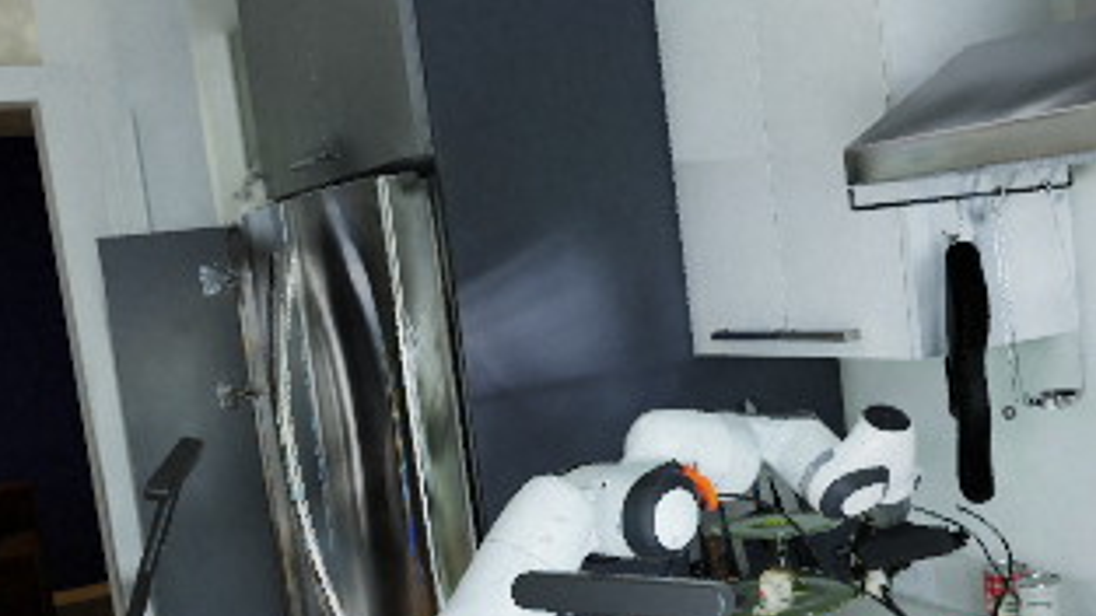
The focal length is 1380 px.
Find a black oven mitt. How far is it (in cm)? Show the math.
Pixel: (968, 358)
Edge pixels: (966, 242), (971, 503)
Size in pixels = √((971 - 966)² + (503 - 242)²) = 261 px
Physical size ≈ 37.6 cm
Depth = focal length · physical size / size in pixels = 1380 · 37.6 / 261 = 198.8 cm
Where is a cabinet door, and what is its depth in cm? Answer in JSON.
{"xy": [698, 19], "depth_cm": 231.3}
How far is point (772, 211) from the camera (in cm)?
222.2
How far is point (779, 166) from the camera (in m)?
2.187
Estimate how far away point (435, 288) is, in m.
2.260
